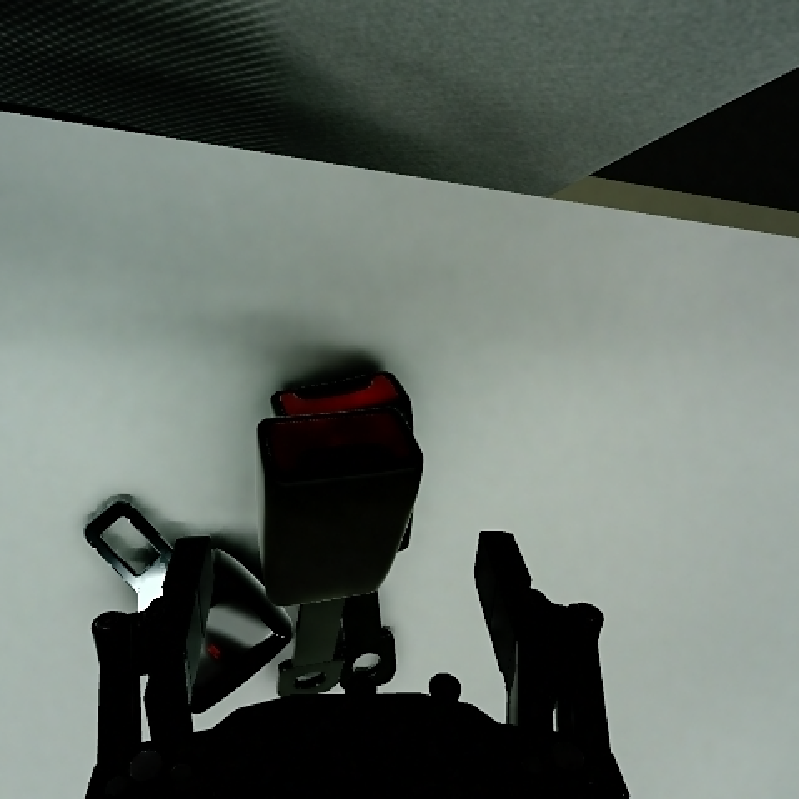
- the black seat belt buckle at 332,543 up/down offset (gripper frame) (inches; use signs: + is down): 1
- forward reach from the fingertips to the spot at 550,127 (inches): 5
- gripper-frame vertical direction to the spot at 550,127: up
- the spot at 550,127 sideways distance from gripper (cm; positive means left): -8
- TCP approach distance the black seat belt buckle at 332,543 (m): 0.03
